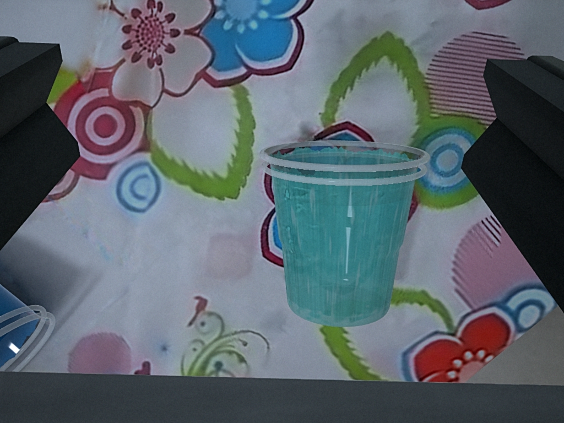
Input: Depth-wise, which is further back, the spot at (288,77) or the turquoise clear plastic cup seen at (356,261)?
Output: The spot at (288,77) is farther.
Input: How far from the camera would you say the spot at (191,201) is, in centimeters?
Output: Close to 27.4 cm.
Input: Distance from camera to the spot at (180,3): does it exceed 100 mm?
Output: Yes
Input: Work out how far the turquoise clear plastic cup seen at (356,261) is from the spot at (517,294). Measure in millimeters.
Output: It's about 123 mm.
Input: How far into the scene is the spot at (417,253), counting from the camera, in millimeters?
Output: That's 278 mm.
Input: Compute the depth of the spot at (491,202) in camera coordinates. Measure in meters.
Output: The spot at (491,202) sits about 0.085 m away.
